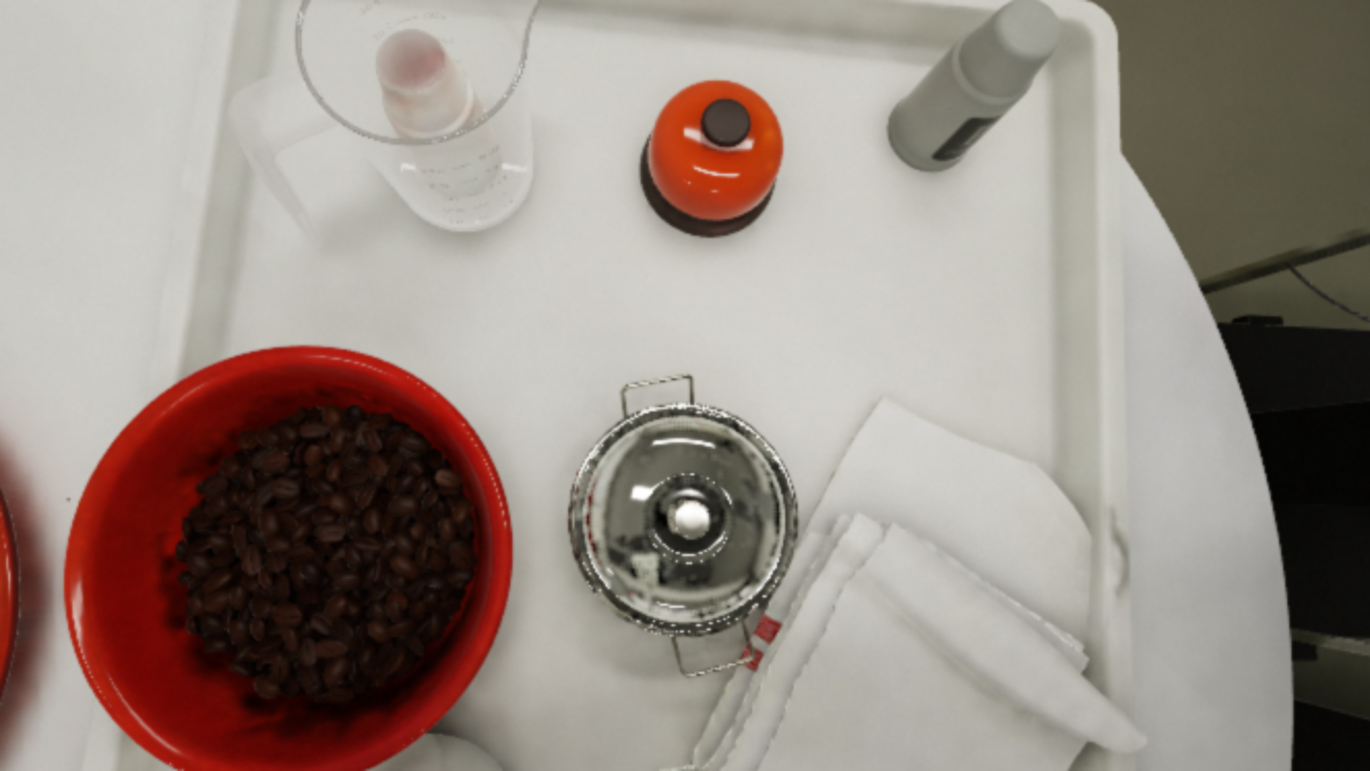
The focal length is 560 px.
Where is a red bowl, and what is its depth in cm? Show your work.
Pixel: (232, 736)
Opposite edges: (64, 568), (511, 568)
Size in pixels = 511 - 64 = 447 px
Real size ≈ 16.3 cm
Depth = focal length · real size / size in pixels = 560 · 16.3 / 447 = 20.4 cm
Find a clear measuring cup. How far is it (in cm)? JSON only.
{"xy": [490, 38], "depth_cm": 24.0}
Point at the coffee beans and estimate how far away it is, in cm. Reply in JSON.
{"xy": [408, 637], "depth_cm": 23.5}
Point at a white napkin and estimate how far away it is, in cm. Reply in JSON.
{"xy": [889, 656], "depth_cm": 24.5}
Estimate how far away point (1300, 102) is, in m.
1.172
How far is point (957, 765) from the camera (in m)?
0.242
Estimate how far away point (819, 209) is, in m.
0.295
